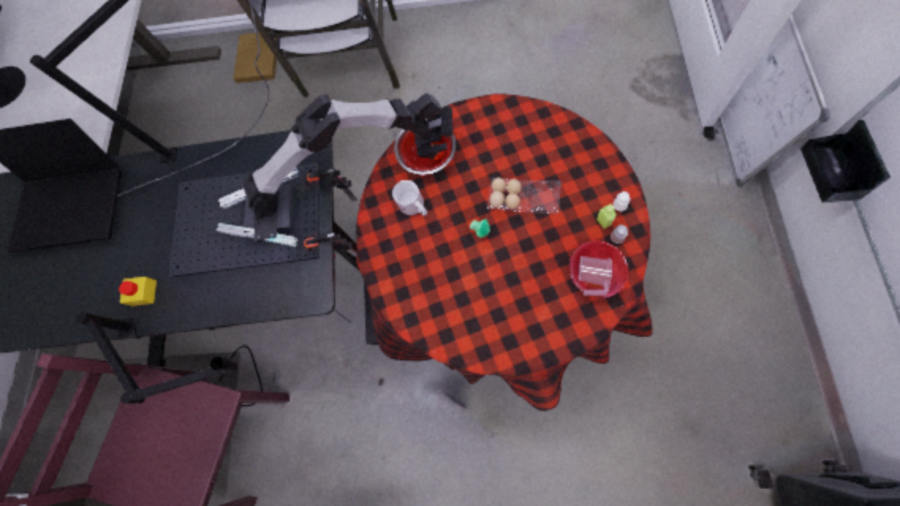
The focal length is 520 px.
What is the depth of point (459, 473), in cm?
204.0
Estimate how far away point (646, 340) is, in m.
2.142
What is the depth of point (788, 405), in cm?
199.3
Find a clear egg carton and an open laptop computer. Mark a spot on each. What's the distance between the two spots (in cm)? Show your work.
Clear egg carton: pixel (540, 192), depth ≈ 164.9 cm
Open laptop computer: pixel (43, 154), depth ≈ 165.0 cm
Difference across the image ≈ 156.6 cm
Depth difference = 165.0 - 164.9 = 0.1 cm
Total distance = sqrt(difference across the image^2 + depth difference^2) = sqrt(156.6^2 + 0.1^2) = 156.6 cm
